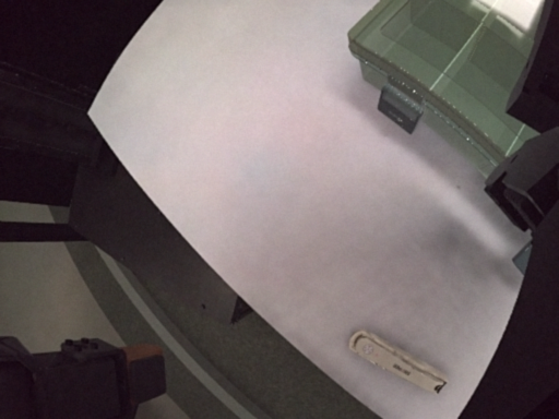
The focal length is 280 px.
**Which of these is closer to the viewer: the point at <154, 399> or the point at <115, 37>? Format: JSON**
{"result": "point at <115, 37>"}

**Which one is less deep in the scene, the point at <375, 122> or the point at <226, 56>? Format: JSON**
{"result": "point at <375, 122>"}

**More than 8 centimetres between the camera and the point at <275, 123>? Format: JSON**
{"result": true}

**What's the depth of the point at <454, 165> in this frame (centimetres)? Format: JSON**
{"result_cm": 13.8}

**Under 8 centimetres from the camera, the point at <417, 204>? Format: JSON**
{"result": false}

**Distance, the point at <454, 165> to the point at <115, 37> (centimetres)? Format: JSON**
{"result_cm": 126.6}

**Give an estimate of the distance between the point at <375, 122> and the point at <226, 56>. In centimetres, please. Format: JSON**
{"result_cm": 13.0}

